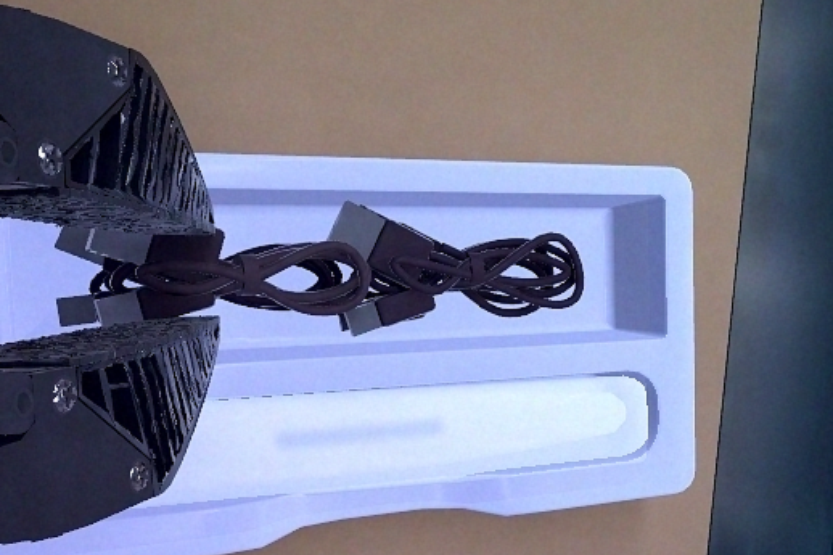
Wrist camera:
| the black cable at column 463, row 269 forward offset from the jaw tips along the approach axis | 47 mm |
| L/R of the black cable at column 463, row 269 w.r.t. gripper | right |
